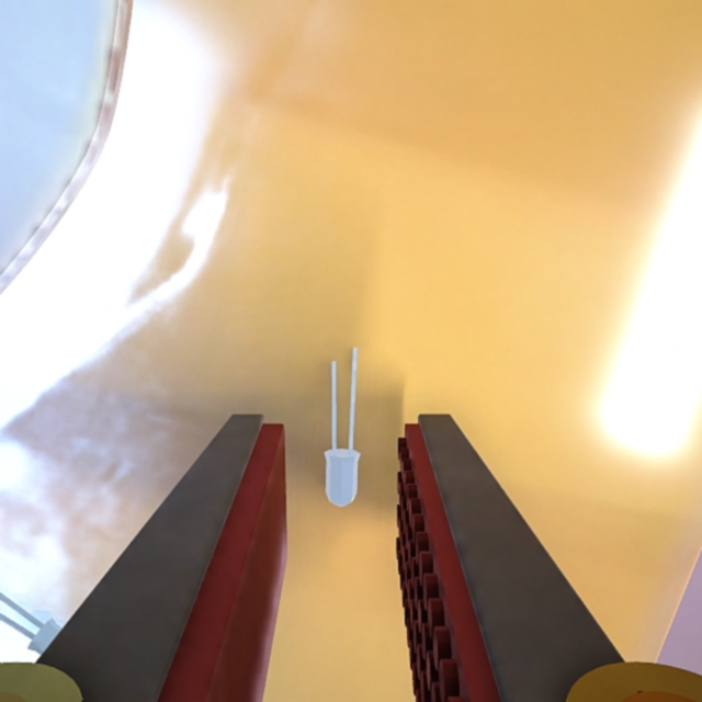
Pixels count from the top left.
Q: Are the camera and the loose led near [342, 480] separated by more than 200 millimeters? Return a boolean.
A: False
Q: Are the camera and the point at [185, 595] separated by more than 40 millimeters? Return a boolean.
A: True
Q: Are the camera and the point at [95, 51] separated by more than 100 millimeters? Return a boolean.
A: False
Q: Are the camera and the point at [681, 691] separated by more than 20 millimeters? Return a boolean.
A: True
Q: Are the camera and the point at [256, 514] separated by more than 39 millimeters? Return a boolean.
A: True
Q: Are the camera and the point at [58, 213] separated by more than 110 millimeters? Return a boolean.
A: False
